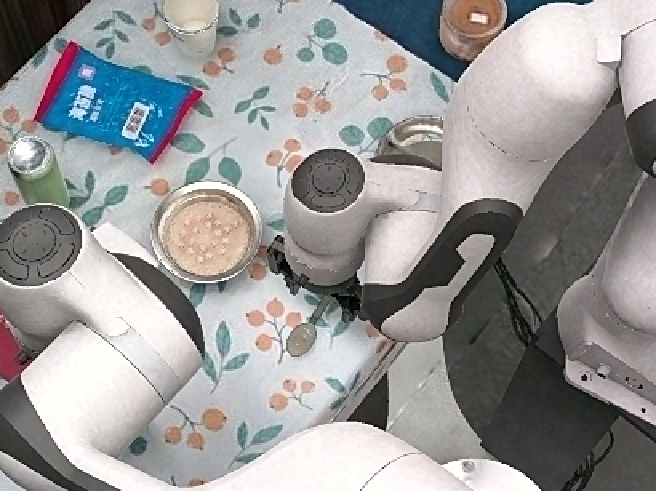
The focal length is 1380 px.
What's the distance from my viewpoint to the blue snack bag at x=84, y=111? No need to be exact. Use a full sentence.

The picture puts the blue snack bag at x=84, y=111 at a depth of 174 centimeters.

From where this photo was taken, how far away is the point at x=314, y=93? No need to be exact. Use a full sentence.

From where the picture was taken, the point at x=314, y=93 is about 179 centimeters away.

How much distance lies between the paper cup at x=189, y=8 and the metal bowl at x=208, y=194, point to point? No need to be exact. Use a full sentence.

The 3D distance between the paper cup at x=189, y=8 and the metal bowl at x=208, y=194 comes to 26 centimeters.

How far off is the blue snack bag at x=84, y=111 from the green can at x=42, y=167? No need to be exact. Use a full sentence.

The distance of the green can at x=42, y=167 from the blue snack bag at x=84, y=111 is about 17 centimeters.

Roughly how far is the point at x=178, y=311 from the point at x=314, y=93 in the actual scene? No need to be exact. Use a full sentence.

A string stretched from the point at x=178, y=311 to the point at x=314, y=93 would measure 80 centimeters.

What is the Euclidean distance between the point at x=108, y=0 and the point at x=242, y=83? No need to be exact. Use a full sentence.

The vector from the point at x=108, y=0 to the point at x=242, y=83 has a length of 22 centimeters.

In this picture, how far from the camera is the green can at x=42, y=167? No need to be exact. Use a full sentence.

The camera is separated from the green can at x=42, y=167 by 160 centimeters.

